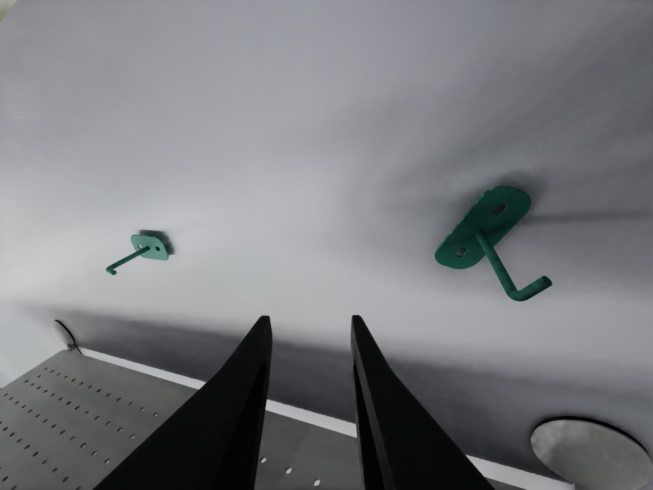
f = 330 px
Question: The green hook assembly at (486, 225) is further than the spot at (217, 400) by how much? [centimetres] Leave out the unit.
Answer: 6.2

Question: What is the direct line distance between the green hook assembly at (486, 225) and the spot at (217, 400)? [centimetres] Leave out the unit.
Answer: 12.2

Question: If I'm looking through this camera, how far away is the spot at (371, 357)? [centimetres] Leave out the unit.
Answer: 9.5

Question: is the spot at (48, 460) closer than 60 cm to the camera
Answer: yes

Question: i need the depth for the spot at (234, 448)
[centimetres] Leave out the unit.
Answer: 10.1

